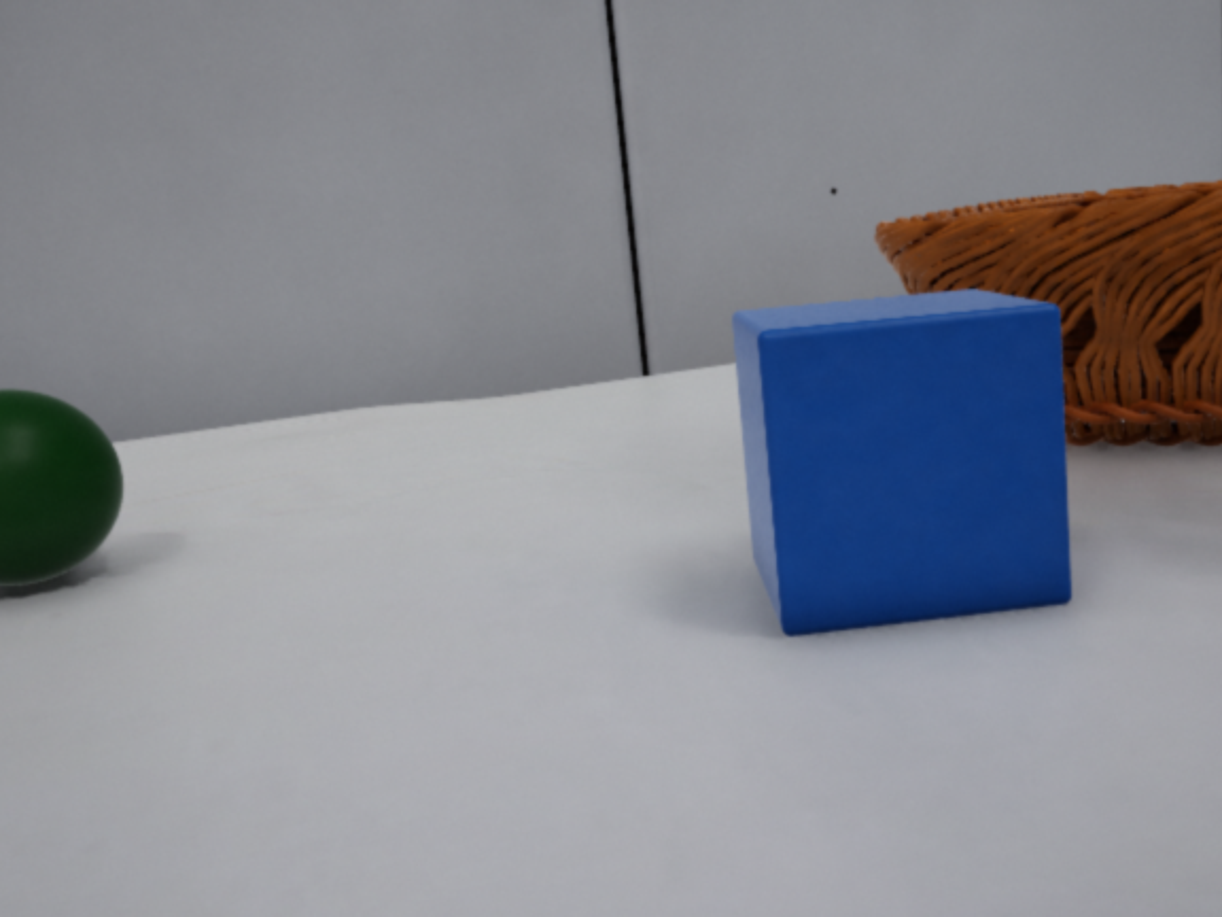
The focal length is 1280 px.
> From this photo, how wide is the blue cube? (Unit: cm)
5.6
